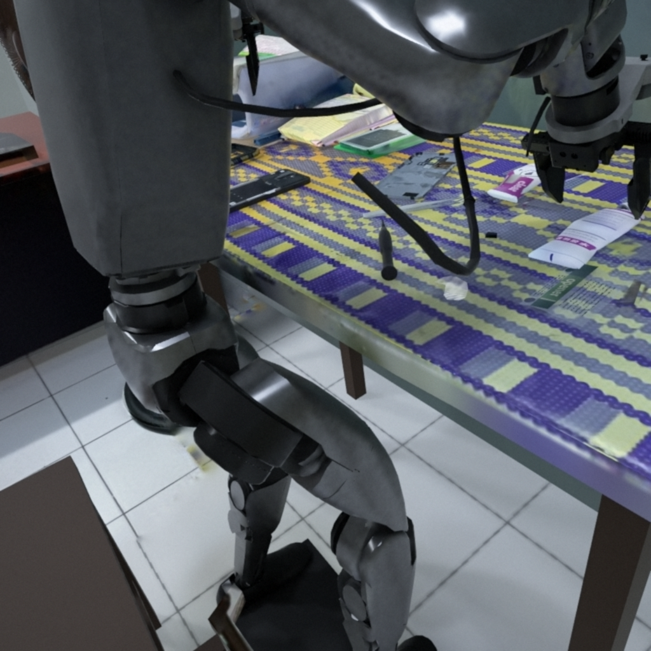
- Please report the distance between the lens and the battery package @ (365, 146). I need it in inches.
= 33.5
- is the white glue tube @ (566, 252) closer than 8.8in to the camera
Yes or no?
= no
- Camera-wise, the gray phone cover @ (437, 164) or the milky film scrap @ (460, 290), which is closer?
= milky film scrap
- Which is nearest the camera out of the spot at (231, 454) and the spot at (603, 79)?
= spot at (603, 79)
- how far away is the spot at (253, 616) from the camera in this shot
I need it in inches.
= 41.3
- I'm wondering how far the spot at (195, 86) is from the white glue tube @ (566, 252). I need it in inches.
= 13.8
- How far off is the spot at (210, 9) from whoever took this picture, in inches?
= 16.0
